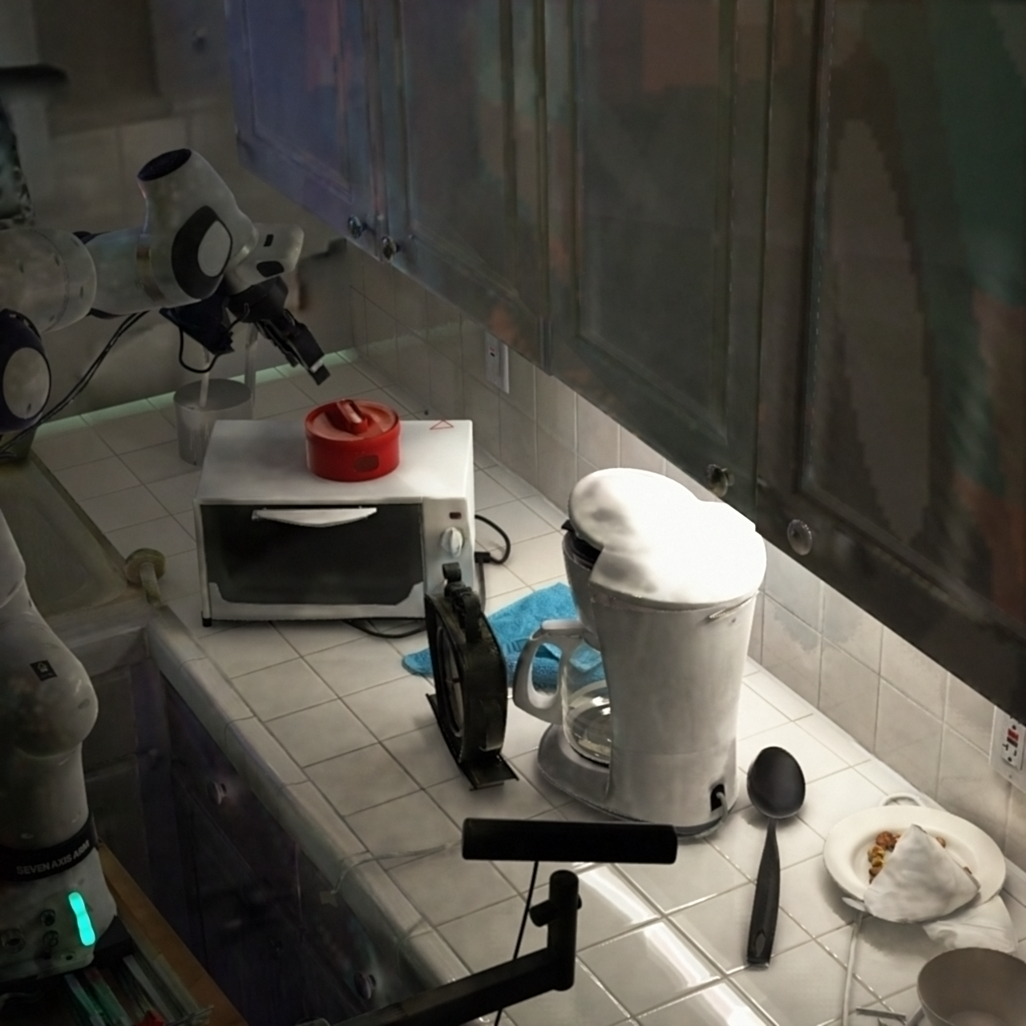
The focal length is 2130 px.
The red lidded container @ (335, 426) less wide than 0.16m? Reply YES or NO.
Answer: YES
If I drew a straight line from the crumpled white napkin @ (936, 888) to the white toaster oven @ (359, 542), how long would it be in metres? Round it. Number only.
Answer: 0.9
From the camera's point of view, which is nearer: the crumpled white napkin or the white toaster oven @ (359, 542)?
Answer: crumpled white napkin
Straight-line distance, the black serving spoon @ (778, 768) to the white coffee maker @ (684, 713) in metres? Round it. Number only.
Answer: 0.2
Compare the depth of the white coffee maker and the red lidded container @ (335, 426). Which is farther?
Answer: red lidded container
How far is the black serving spoon from me, looking through this camera in metres? Round it. Number only.
Answer: 2.4
